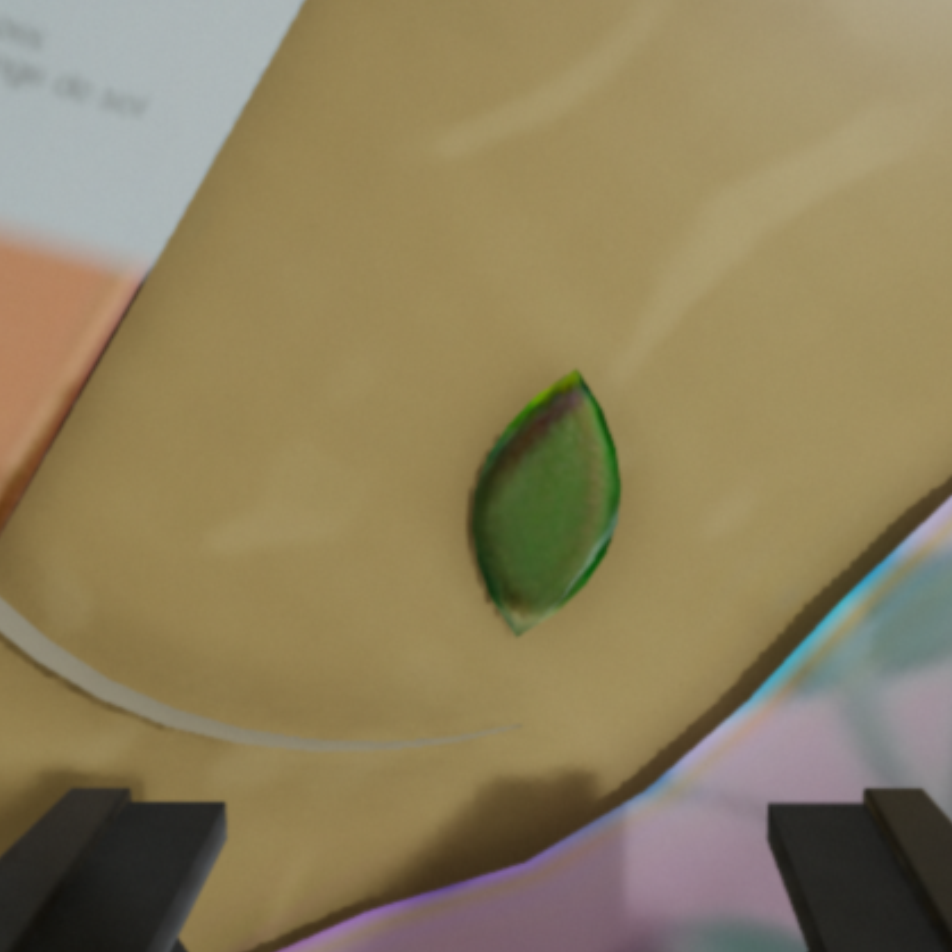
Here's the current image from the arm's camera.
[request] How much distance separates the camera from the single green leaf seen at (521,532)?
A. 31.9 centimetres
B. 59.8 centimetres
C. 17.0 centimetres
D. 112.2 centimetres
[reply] C
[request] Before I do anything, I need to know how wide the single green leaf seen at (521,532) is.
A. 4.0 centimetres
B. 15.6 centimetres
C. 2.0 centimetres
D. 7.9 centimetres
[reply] C
